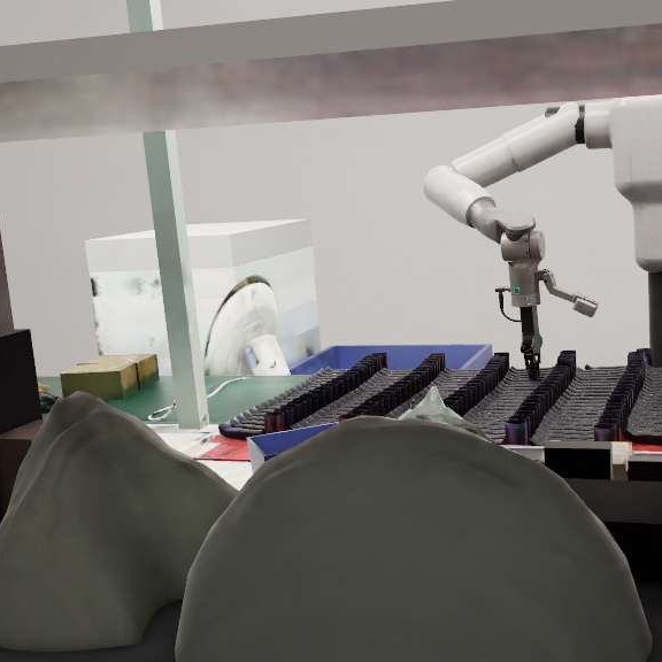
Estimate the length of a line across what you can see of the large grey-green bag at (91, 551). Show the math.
Actual span ≈ 25.4 cm
Endpoints: (40, 651), (154, 431)
Apparent span = √((154 − 40)² + (651 − 431)²) = 248 px
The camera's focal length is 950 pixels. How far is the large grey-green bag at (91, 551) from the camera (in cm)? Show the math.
Depth = focal length × actual span / apparent span = 950 × 25.4 / 248 = 97.3 cm
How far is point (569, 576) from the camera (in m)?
0.834
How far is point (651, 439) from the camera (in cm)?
149.3
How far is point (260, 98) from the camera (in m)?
0.961
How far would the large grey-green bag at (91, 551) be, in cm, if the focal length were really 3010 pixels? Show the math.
Depth = focal length × actual span / apparent span = 3010 × 25.4 / 248 = 308.3 cm
